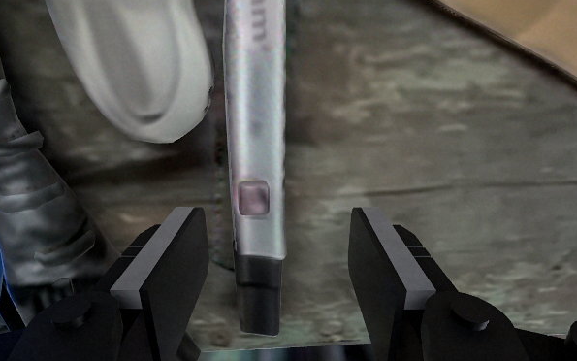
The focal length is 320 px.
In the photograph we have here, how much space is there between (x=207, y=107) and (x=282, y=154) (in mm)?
24

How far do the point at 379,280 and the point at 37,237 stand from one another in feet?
0.284

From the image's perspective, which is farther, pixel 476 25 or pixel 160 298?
pixel 476 25

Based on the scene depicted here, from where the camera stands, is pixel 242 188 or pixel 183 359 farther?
pixel 183 359

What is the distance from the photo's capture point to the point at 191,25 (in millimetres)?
75

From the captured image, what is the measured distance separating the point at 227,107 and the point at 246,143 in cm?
1.0

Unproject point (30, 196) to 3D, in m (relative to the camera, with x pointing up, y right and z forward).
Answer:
(-0.004, -0.067, 0.083)

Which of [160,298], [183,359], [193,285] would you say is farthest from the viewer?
[183,359]

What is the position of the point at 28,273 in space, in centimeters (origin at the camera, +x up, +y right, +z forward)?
(-2.4, -6.7, 8.2)

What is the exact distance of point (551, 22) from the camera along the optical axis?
8.6 cm

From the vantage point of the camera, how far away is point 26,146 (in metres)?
0.083

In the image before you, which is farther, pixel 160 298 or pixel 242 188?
pixel 242 188

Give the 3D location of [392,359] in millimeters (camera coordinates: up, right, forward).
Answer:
(-34, 20, 61)

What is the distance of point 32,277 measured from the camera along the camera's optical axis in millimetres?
83

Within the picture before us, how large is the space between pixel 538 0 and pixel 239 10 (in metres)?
0.077

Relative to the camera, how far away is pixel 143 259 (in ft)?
0.208

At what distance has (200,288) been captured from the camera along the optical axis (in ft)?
0.285

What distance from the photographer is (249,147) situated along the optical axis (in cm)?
8.6

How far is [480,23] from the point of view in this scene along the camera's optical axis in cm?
8.6

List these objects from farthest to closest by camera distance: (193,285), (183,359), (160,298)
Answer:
(183,359) → (193,285) → (160,298)

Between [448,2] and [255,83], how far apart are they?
0.055 meters

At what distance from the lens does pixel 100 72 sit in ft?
0.224
